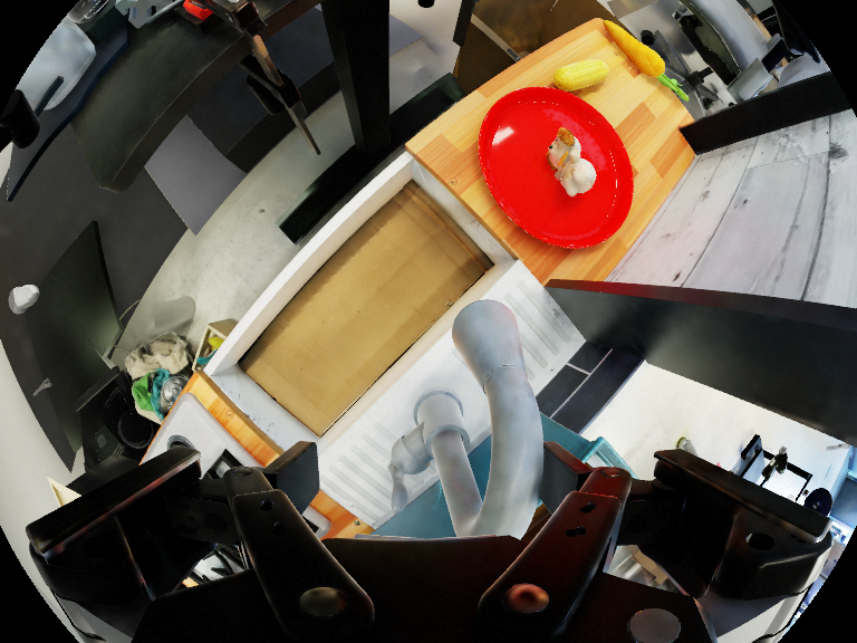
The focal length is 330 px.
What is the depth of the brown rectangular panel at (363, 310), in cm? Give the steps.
Actual size ~ 14.9 cm
Edge pixels: (320, 267), (405, 352)
Size in pixels = sqrt((405 - 320)**2 + (352 - 267)**2) = 120 px
Distance from the camera = focal length * actual size / size in pixels = 330 * 14.9 / 120 = 41.0 cm
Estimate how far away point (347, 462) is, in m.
0.317
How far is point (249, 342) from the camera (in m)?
0.356
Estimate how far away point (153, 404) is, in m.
0.674
